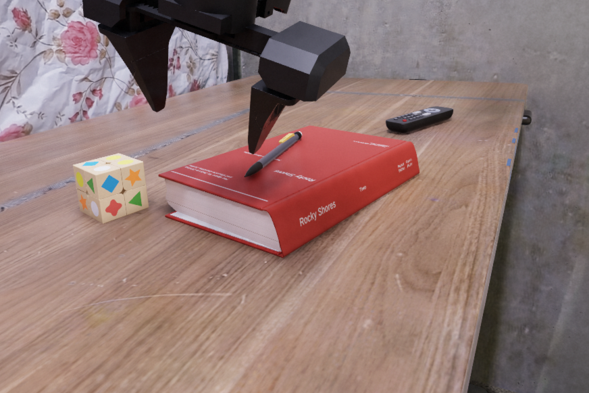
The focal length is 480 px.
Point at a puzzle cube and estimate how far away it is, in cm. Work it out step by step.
Location: (111, 175)
Edges: (77, 193), (145, 182)
Span in the image = √((145 − 77)² + (193 − 182)²) = 69 px
Actual span ≈ 6.7 cm
Depth = focal length × actual span / span in the image = 480 × 6.7 / 69 = 46.6 cm
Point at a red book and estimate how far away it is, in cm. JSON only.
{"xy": [267, 202], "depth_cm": 39.4}
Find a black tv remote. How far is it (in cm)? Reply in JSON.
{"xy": [421, 116], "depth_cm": 74.6}
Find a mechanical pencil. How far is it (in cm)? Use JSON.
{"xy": [298, 135], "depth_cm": 56.7}
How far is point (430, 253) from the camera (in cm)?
37.9
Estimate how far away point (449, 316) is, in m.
0.30
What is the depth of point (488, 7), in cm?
112.7
